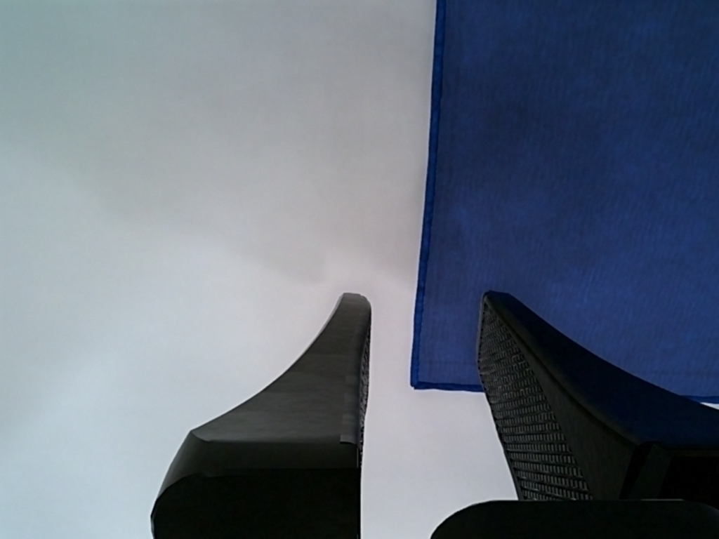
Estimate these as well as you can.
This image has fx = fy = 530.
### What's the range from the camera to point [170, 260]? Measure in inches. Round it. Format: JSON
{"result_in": 6}

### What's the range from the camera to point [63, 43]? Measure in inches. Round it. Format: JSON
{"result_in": 5}

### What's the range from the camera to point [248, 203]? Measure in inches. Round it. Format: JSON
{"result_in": 6}

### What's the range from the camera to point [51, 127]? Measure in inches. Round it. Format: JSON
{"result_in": 6}

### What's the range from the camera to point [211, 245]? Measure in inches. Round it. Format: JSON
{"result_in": 6}

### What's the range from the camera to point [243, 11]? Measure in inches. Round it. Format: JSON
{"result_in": 5}

